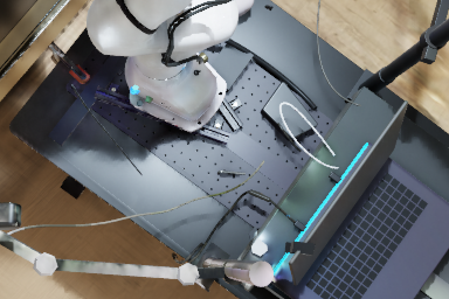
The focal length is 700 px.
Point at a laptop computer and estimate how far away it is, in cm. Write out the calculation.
Pixel: (329, 266)
Endpoints: (333, 188), (437, 264)
Size in the image = √((437 - 333)² + (264 - 188)²) = 129 px
True size ≈ 27.8 cm
Depth = focal length · true size / size in the image = 700 · 27.8 / 129 = 150.9 cm
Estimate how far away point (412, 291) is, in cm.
150.3
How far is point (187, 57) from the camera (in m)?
1.259
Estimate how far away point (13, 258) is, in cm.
229.0
